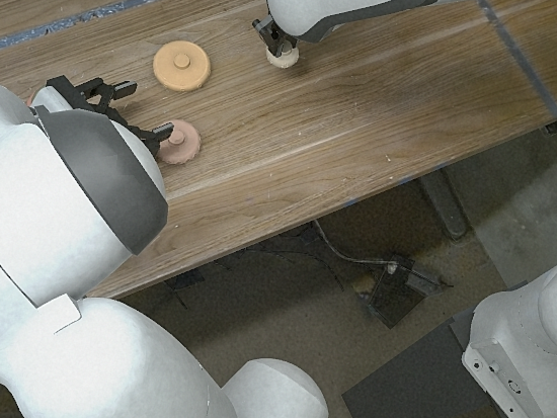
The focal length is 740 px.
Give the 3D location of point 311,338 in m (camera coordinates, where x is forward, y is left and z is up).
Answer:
(1.963, -0.088, -0.345)

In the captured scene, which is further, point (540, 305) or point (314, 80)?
point (314, 80)

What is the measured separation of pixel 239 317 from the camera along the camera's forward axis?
6.436ft

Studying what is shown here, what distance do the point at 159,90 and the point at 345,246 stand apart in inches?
39.22

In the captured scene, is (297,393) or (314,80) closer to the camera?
(297,393)

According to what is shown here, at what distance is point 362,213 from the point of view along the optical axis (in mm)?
2117

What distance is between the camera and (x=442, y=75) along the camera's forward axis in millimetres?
1278

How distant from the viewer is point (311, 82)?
124.1 cm

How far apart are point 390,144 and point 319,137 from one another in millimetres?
118

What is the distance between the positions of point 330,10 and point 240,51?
473mm

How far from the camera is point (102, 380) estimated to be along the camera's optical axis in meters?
0.431

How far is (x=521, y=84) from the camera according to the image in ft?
4.232

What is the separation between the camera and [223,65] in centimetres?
123.4

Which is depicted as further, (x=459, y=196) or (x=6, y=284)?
(x=459, y=196)

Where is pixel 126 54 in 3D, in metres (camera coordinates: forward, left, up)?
(1.220, 0.251, 0.255)

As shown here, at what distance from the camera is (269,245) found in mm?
2047

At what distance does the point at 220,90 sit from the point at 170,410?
815mm
